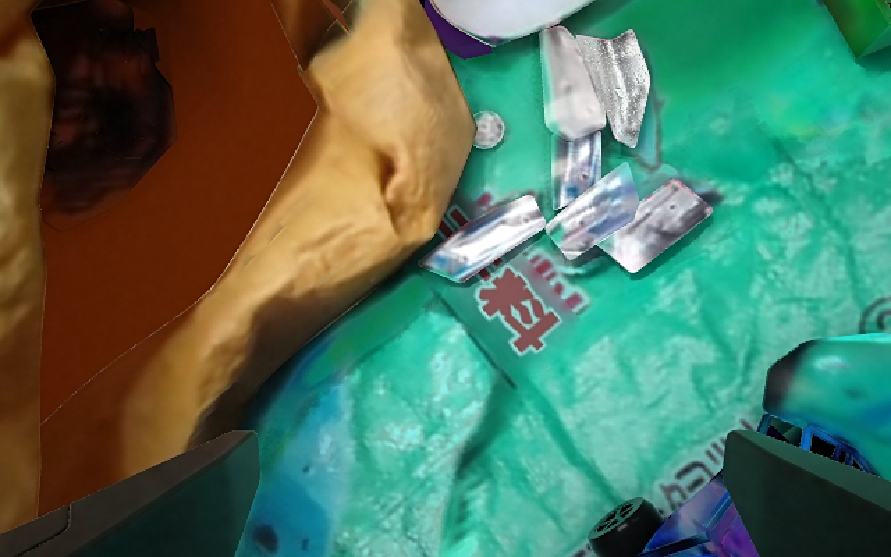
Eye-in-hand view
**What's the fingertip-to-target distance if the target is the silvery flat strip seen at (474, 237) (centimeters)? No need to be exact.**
16cm

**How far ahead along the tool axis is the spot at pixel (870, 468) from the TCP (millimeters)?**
72mm

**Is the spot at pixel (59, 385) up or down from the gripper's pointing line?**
down

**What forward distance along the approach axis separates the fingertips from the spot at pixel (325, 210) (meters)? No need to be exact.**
0.12m

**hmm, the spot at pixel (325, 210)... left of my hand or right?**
left

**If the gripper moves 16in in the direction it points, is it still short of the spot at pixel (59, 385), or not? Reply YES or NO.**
NO

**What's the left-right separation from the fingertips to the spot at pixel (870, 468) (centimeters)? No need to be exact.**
13cm to the right

